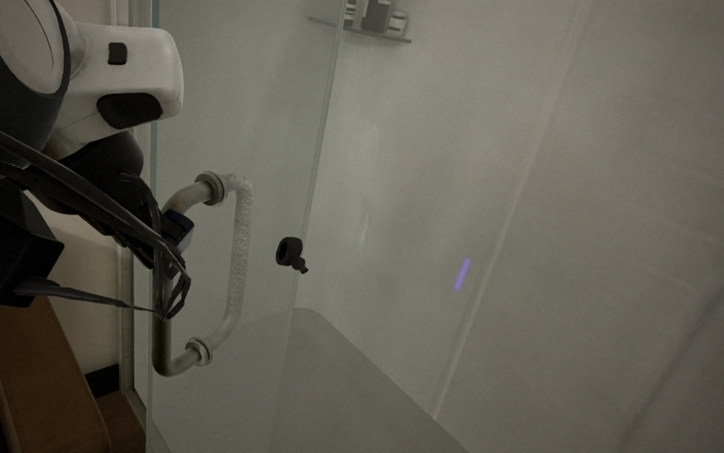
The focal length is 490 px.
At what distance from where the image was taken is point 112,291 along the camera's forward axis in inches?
57.91

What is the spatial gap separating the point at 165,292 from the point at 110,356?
1.329 meters

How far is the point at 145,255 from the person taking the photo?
1.327 feet

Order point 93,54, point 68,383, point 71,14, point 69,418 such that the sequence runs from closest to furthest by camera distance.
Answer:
point 93,54 < point 69,418 < point 68,383 < point 71,14

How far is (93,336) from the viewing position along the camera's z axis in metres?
1.500

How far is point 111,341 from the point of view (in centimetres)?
155.1

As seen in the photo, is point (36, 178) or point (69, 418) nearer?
point (36, 178)

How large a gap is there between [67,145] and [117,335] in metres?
1.461

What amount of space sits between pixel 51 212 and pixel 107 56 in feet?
3.828

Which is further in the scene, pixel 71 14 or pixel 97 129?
pixel 71 14

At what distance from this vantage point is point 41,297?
0.925m

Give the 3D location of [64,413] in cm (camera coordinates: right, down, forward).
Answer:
(-43.7, 27.4, 72.3)

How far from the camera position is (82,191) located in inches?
6.30

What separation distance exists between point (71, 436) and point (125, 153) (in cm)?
56.5

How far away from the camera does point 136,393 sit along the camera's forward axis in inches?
64.17

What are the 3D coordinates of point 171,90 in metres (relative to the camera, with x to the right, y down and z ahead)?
(-0.109, -0.078, 0.280)

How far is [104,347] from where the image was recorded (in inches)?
60.80

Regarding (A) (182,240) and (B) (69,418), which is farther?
(B) (69,418)

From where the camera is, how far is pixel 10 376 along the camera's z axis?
760mm

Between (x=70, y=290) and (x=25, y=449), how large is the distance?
0.589 metres

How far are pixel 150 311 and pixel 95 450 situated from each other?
0.596 m

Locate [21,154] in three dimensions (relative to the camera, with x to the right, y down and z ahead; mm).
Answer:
(-99, -21, 143)

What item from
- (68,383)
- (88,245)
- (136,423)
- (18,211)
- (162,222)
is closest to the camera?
(18,211)
